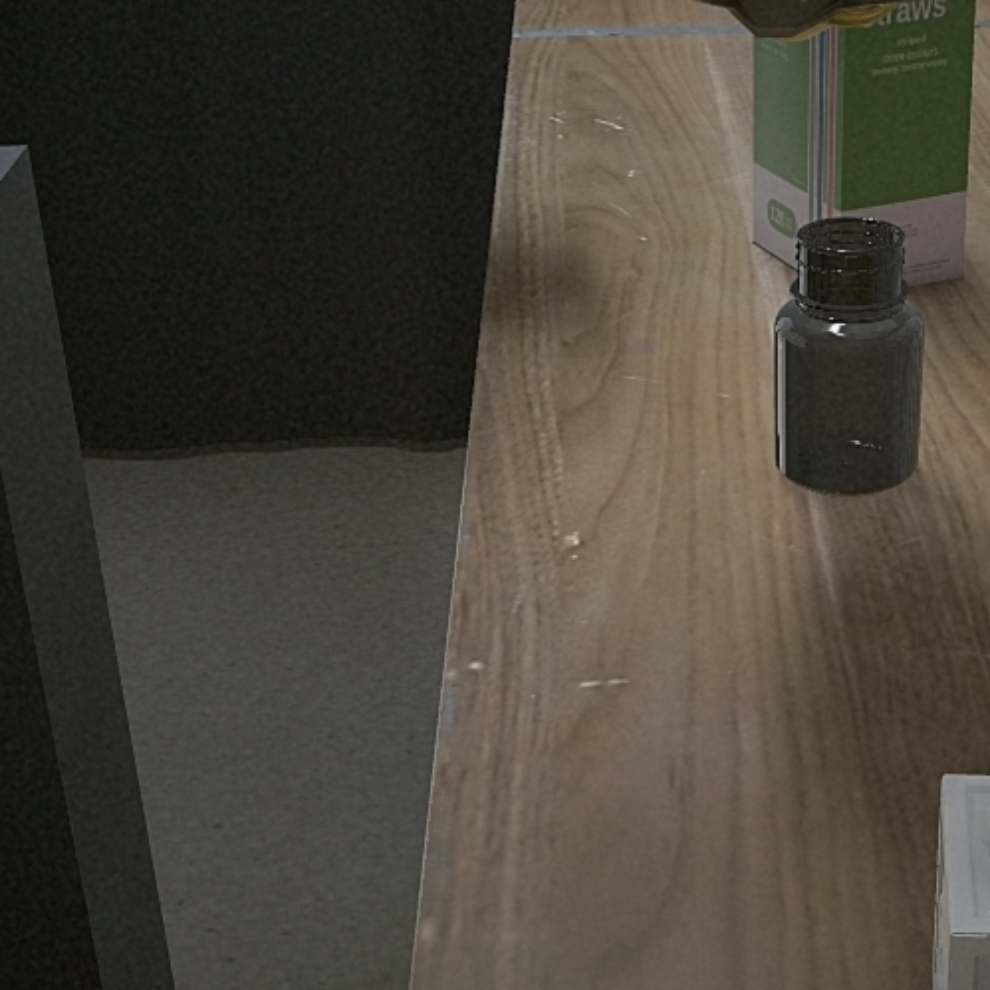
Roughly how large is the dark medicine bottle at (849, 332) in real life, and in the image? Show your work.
Physical size ≈ 8.8 cm
Edges: (849, 216), (849, 497)
Size in the image = 497 − 216 = 281 px
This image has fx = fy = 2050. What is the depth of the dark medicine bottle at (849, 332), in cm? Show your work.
Distance = focal length × physical size ÷ size in the image = 2050 × 8.8 ÷ 281 = 64.2 cm
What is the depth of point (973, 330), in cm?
77.1
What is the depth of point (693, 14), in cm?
122.4
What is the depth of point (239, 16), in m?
2.483
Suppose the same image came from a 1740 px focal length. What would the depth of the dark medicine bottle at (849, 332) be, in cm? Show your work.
Distance = focal length × physical size ÷ size in the image = 1740 × 8.8 ÷ 281 = 54.5 cm
